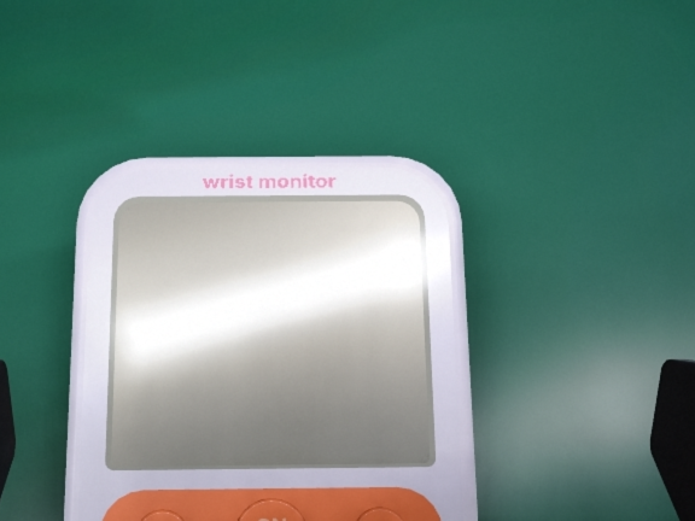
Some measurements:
**Question:** From the tips of the fingers, how far is it to the spot at pixel (479,139) in centimetres? Write numbers in words.
**Answer:** Nine centimetres

**Question:** How far is the spot at pixel (74,91) from where the fingertips are in centimetres? Write numbers in words.
**Answer:** Eleven centimetres

